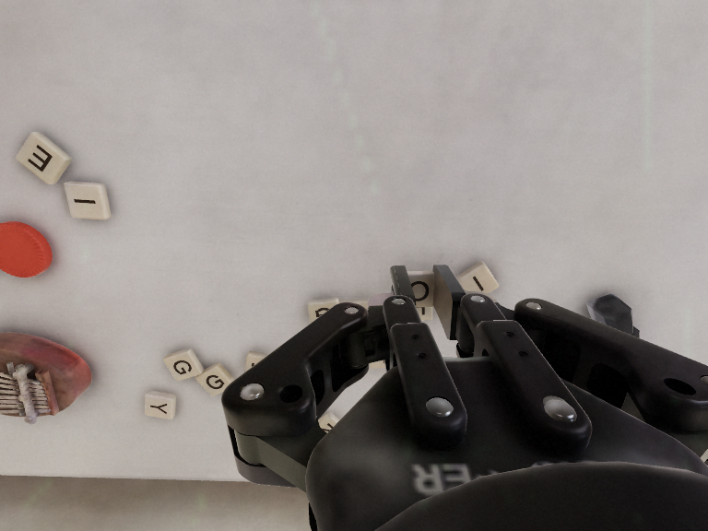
<question>How far forward is the red disc located at (15, 250), measured from the fingertips along where the gripper points, in mm?</question>
<answer>20</answer>
<question>What is the Euclidean distance from the gripper fingertips to the brown kalimba located at (64, 378), in mm?</question>
<answer>220</answer>
<question>What's the sideways correction so the jaws line up with the red disc located at (15, 250), in mm? Count right as positive.</question>
<answer>-223</answer>
